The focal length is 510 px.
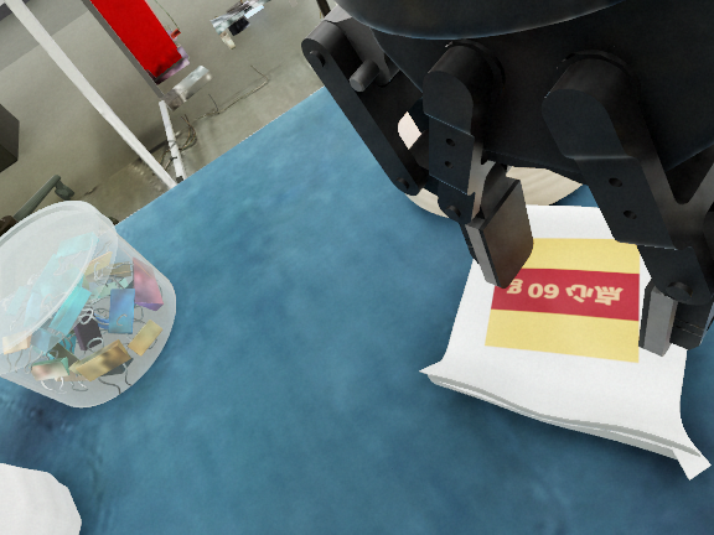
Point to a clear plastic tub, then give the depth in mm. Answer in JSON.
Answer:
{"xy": [104, 346], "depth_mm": 256}

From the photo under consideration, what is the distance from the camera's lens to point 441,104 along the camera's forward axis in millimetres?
110

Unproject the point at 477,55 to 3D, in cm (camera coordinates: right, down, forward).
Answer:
(2.4, -4.2, 10.3)

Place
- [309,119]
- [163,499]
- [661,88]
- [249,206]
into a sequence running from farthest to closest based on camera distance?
[309,119] > [249,206] > [163,499] > [661,88]

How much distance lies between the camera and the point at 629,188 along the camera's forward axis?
0.100 m

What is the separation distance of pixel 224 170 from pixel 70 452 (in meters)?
0.206

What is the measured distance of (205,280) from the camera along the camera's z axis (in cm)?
31.0

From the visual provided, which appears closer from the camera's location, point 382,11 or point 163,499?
point 382,11

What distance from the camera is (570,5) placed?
0.202ft

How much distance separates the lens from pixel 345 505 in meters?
0.206

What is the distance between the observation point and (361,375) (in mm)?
236

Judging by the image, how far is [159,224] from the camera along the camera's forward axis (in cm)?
36.0

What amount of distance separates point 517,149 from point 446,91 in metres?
0.025

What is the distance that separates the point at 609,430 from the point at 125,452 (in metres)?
0.223

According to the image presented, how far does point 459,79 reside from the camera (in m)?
0.101

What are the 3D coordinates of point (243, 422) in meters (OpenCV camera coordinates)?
(-0.055, 0.075, 0.244)

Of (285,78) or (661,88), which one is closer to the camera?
(661,88)

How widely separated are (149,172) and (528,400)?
1.865 metres
